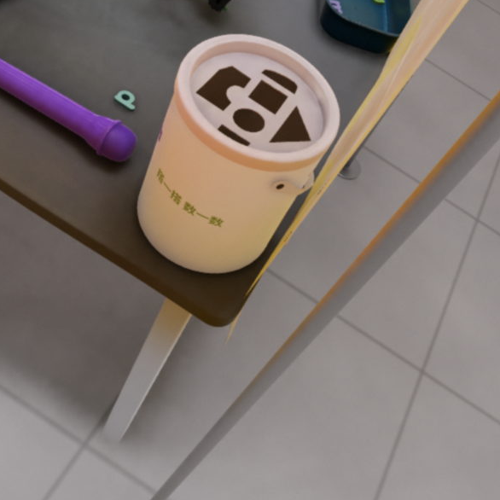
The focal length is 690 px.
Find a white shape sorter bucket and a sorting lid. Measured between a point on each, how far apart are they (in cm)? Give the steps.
White shape sorter bucket: at (210, 214), depth ≈ 74.6 cm
Sorting lid: at (313, 92), depth ≈ 77.7 cm
Gap in the image plane ≈ 17.8 cm
Depth gap = 77.7 − 74.6 = 3.1 cm
Total distance = √(gap in the image plane² + depth gap²) = √(17.8² + 3.1²) = 18.1 cm
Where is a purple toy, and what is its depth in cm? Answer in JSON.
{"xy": [79, 119], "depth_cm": 86.3}
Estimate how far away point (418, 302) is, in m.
1.875
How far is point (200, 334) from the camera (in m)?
1.595
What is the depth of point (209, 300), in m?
0.816
